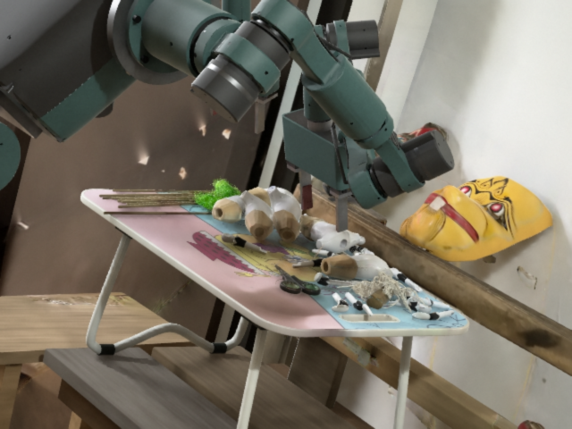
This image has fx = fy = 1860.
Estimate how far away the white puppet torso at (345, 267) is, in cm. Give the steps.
True size ≈ 10.7 cm
Opposite edges: (321, 267), (388, 267)
Apparent size = 388 - 321 = 67 px
Distance = focal length · true size / apparent size = 1860 · 10.7 / 67 = 297.0 cm
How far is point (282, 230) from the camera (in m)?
2.966
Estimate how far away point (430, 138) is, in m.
2.481
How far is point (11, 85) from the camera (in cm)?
244.7
